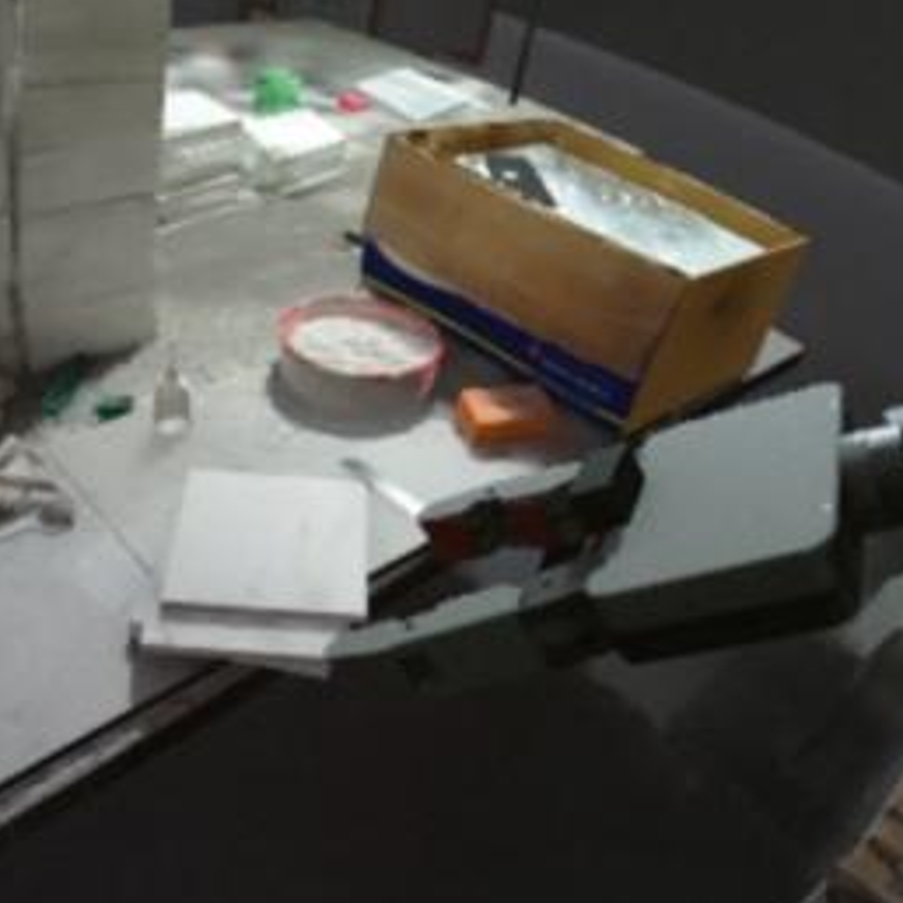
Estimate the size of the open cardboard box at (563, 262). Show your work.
Physical span ≈ 50.7 cm
Opposite edges: (378, 170), (755, 358)
Span in pixels = √((755 − 378)² + (358 − 170)²) = 421 px
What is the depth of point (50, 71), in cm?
67.6
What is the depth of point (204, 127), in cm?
111.3
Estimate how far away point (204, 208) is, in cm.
119.9
